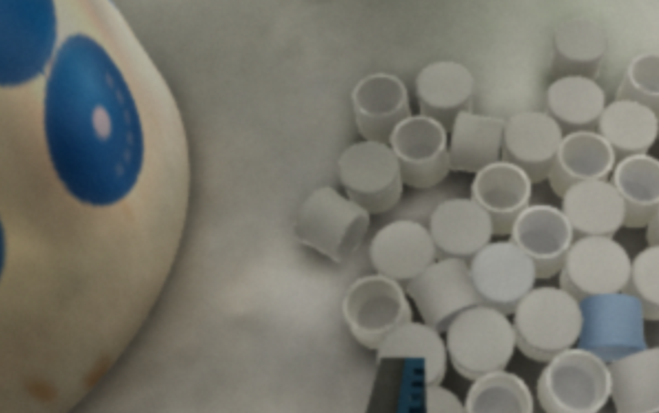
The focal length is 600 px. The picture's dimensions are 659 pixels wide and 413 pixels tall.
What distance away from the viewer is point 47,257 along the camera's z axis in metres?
0.169

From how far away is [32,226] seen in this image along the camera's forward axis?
16.2 centimetres

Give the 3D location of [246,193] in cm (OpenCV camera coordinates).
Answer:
(-2.7, -0.4, 23.2)

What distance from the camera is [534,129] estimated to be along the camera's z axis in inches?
7.90

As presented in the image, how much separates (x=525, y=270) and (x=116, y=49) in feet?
0.451

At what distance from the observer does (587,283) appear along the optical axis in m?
0.172

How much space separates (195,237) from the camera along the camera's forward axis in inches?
8.95

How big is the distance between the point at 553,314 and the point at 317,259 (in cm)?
8.4

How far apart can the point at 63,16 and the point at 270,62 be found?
0.097 metres

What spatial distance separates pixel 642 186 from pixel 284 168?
0.430 feet

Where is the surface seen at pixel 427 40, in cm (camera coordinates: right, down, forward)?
(4.2, -6.6, 24.8)

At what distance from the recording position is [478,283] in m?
0.180

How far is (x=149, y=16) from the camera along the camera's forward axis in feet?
0.920

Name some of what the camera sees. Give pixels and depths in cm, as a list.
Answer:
- small white cylinder (593, 255): 17.6 cm
- small pale cylinder (514, 277): 17.8 cm

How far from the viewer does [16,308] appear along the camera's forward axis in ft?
0.547
